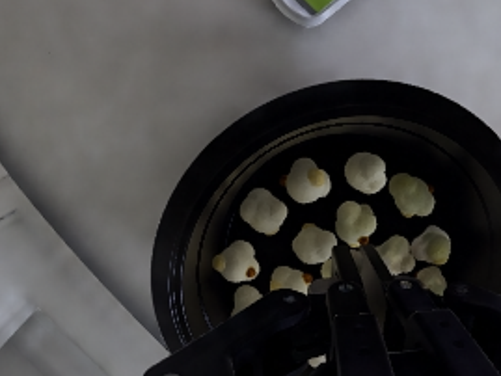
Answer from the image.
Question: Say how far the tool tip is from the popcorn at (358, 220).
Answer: about 2.3 centimeters

